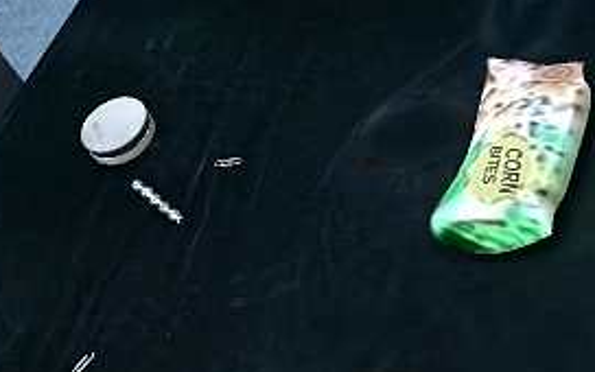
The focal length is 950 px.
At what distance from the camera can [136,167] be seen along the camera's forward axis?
990mm

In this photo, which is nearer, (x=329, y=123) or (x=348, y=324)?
(x=348, y=324)

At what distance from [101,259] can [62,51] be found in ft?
1.101

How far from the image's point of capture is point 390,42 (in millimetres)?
981

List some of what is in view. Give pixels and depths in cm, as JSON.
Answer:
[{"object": "white round tin cover", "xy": [112, 114], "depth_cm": 101.4}]

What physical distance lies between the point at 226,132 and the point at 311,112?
91mm

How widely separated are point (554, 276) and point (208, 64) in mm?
474

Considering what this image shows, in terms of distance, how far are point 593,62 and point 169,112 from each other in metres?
0.435

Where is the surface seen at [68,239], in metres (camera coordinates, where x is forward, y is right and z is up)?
(0.958, -0.226, -0.054)

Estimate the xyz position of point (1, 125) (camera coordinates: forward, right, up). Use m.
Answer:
(1.107, -0.334, 0.066)

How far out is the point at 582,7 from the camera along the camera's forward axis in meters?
0.922

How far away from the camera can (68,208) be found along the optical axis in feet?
3.232

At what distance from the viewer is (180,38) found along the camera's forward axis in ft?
3.605

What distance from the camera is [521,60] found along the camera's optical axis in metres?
0.906

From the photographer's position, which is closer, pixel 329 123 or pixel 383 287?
pixel 383 287

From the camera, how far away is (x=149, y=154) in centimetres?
99.6

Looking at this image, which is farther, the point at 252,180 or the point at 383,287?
the point at 252,180

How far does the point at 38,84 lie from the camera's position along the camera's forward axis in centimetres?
113.3
